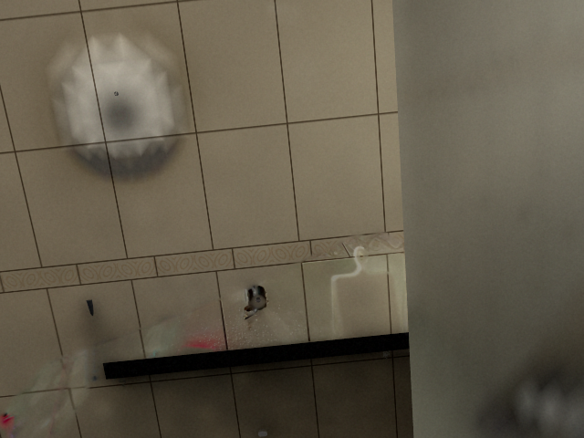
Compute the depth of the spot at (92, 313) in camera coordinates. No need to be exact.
6 feet
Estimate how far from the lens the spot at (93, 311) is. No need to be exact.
6 feet
